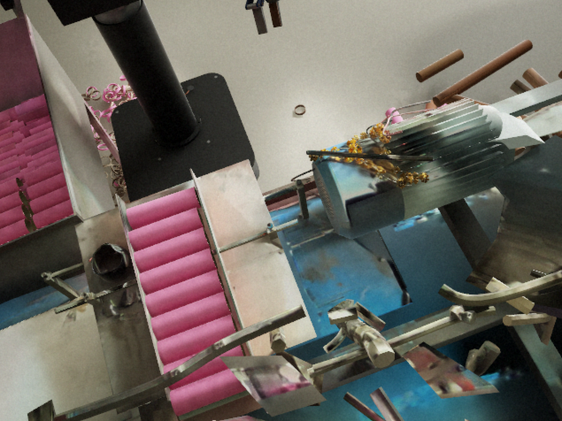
[request] The spot at (119, 31) or the metal strip at (126, 224), farther from camera?
[reply] the spot at (119, 31)
[request] From where this photo was taken, how far away is the black hollow cylinder at (103, 263)? Round it.
[reply] about 1.3 metres
[request] Is the spot at (138, 278) less than 3 metres out from the lens?
[reply] yep
[request] Depth-wise, which is further back, the spot at (456, 193) or the spot at (167, 97)?
[reply] the spot at (167, 97)
[request] Estimate depth: the spot at (207, 274). Round it.
[reply] about 1.2 metres
